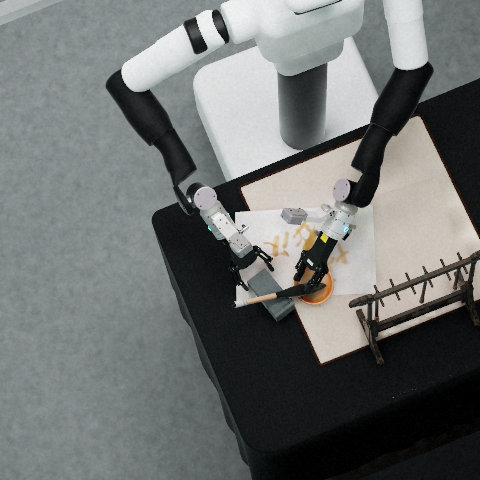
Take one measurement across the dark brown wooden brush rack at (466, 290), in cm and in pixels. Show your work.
Actual size ~ 28.3 cm
Edges: (363, 330), (473, 287)
Apparent size = sqrt((473 - 363)**2 + (330 - 287)**2) = 118 px
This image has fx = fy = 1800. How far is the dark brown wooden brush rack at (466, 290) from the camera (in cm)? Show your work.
Distance = focal length * actual size / apparent size = 1800 * 28.3 / 118 = 431.7 cm
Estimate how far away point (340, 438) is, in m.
4.486
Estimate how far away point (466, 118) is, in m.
4.551
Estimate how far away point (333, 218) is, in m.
4.338
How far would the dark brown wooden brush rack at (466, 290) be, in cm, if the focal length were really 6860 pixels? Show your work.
Distance = focal length * actual size / apparent size = 6860 * 28.3 / 118 = 1645.2 cm
